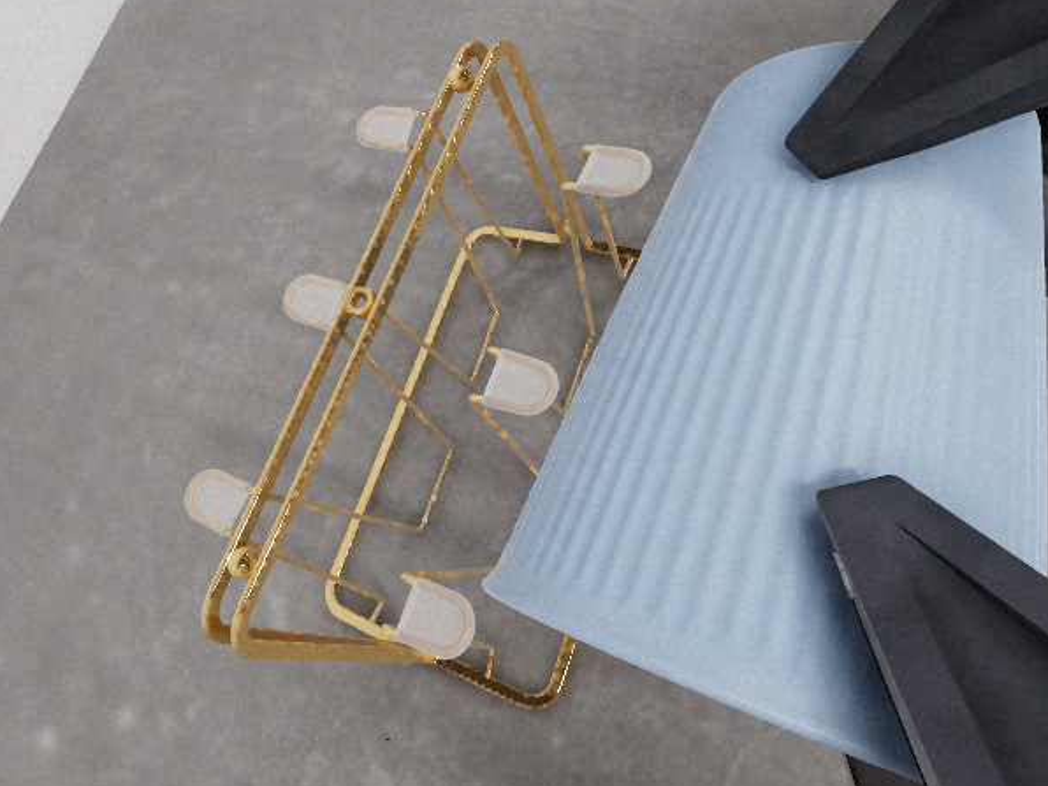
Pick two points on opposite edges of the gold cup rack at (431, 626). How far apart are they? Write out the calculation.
Actual size ≈ 25.6 cm
Opposite edges: (364, 661), (473, 40)
Size in pixels = sqrt((473 - 364)^2 + (661 - 40)^2) = 630 px
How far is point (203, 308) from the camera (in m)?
0.50
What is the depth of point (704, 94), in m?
0.43
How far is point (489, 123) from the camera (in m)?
0.48
